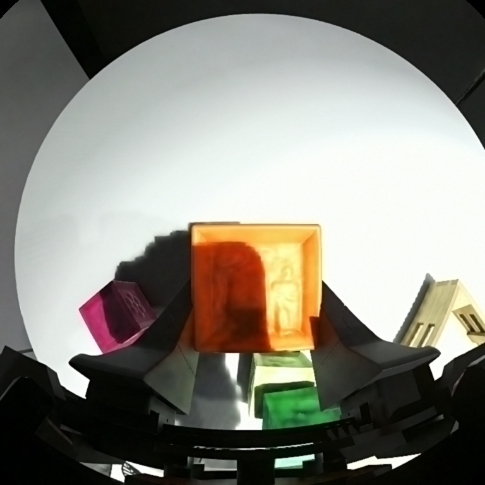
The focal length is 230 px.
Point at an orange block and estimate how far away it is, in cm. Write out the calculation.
Location: (233, 266)
Opposite edges: (191, 288), (321, 288)
Size in pixels = 321 - 191 = 130 px
Real size ~ 5.3 cm
Distance from the camera = focal length * real size / size in pixels = 230 * 5.3 / 130 = 9.4 cm
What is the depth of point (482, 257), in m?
0.237
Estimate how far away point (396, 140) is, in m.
0.279
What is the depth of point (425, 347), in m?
0.051
